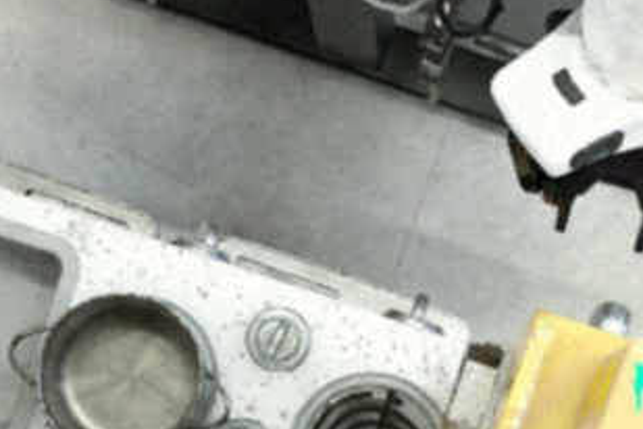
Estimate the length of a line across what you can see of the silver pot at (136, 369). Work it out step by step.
Actual span ≈ 13.4 cm
Opposite edges: (48, 416), (197, 341)
Span in pixels = √((197 − 48)² + (416 − 341)²) = 167 px
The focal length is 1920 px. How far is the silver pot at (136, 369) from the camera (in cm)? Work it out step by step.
Depth = focal length × actual span ÷ span in pixels = 1920 × 13.4 ÷ 167 = 154.1 cm
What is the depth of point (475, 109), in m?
2.125
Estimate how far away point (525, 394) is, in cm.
110.4
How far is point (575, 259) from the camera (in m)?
2.144
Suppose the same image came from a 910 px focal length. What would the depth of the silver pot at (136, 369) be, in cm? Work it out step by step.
Depth = focal length × actual span ÷ span in pixels = 910 × 13.4 ÷ 167 = 73.0 cm
